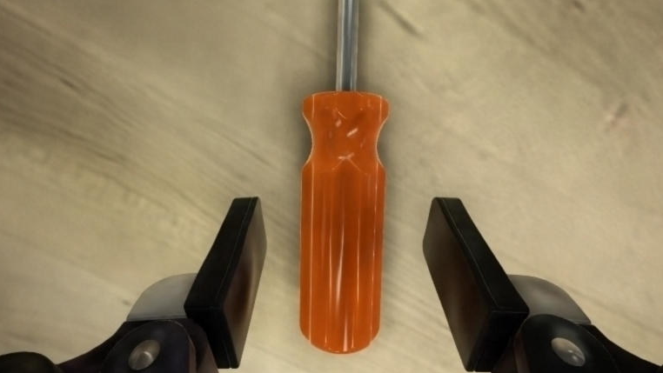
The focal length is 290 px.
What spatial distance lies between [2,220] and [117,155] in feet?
0.192

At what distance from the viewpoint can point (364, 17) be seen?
0.109m

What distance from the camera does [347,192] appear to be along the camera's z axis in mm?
91

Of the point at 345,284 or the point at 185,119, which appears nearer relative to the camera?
the point at 345,284

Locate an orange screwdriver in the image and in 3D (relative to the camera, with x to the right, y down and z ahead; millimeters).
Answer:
(331,214), at (0, 9, 90)

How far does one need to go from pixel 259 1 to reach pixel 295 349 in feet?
0.487

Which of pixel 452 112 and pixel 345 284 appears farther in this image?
pixel 452 112

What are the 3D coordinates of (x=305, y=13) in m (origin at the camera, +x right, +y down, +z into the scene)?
(-0.010, -0.065, 0.109)

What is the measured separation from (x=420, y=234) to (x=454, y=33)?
81 millimetres

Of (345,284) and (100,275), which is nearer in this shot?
(345,284)

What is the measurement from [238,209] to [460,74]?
0.320 feet

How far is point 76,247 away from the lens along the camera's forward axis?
12.4 cm

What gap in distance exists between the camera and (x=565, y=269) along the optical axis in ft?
0.423

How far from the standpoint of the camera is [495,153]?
119 mm

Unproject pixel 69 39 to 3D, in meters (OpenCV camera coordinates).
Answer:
(-0.099, -0.056, 0.110)

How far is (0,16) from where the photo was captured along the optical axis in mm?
108

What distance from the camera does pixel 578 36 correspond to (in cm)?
11.1

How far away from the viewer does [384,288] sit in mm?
130
